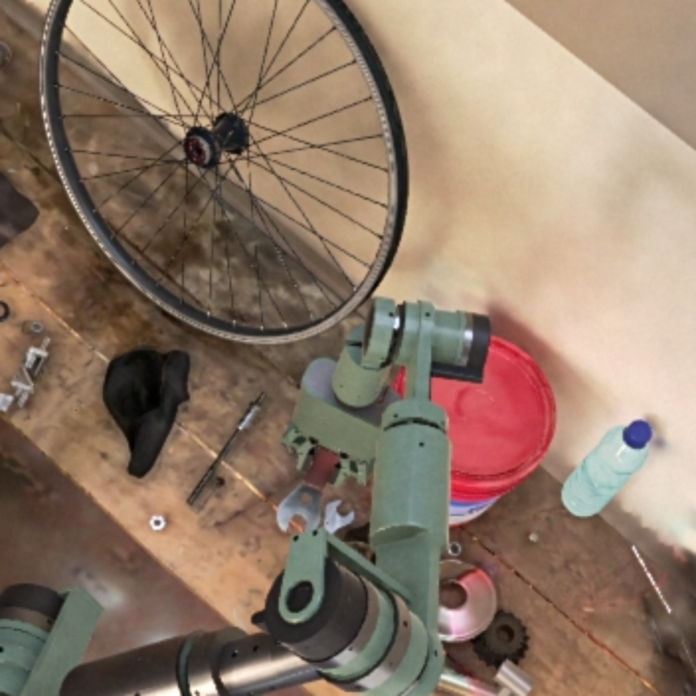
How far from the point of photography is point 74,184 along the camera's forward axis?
173.1 cm

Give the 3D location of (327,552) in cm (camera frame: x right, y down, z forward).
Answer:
(-1.4, 14.4, 93.8)

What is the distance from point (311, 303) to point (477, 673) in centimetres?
53.2

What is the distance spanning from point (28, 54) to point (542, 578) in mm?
1009

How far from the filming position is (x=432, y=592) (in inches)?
39.35

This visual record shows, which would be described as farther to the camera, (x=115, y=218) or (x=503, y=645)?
(x=115, y=218)

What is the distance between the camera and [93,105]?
6.144 ft

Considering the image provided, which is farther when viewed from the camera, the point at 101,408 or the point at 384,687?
the point at 101,408

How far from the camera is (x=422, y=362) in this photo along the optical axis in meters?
1.116

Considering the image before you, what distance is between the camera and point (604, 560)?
1.686 meters

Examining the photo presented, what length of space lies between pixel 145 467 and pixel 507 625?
0.481 meters

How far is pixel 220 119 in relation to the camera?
60.52 inches

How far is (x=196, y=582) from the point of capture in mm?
1595

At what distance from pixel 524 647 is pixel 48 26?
946 millimetres

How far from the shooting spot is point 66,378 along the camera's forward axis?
5.531 feet

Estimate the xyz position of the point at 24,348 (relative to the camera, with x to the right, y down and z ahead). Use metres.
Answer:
(-0.403, 0.002, 1.695)

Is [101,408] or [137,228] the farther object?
[137,228]
